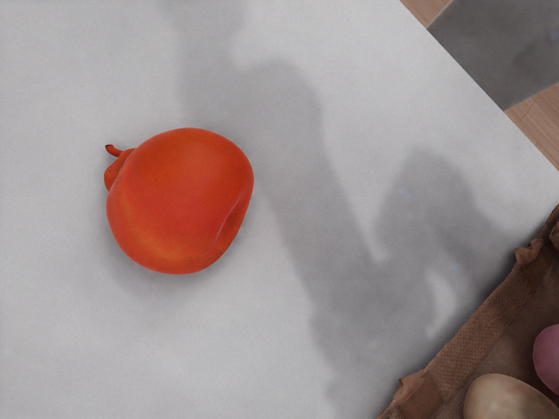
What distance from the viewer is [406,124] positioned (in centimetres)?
29.5

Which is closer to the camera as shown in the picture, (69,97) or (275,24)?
(69,97)

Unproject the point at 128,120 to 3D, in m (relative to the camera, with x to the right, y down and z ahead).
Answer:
(-0.108, -0.064, 0.235)

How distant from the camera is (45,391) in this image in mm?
194

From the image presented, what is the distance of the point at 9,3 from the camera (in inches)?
9.06

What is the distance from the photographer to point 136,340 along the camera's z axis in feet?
0.69

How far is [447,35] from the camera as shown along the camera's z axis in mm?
514

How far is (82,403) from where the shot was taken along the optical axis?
19.8 cm

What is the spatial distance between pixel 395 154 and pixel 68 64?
26.3 cm

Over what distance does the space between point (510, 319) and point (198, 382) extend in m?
0.25

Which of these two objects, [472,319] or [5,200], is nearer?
[5,200]

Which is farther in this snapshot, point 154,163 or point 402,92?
point 402,92

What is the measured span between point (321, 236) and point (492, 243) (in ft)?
0.54

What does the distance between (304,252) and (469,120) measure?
0.698 ft

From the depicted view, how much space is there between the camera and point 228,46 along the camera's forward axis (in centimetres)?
26.6

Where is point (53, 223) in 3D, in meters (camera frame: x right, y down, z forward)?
(-0.146, 0.009, 0.212)

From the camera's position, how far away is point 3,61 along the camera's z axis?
8.75 inches

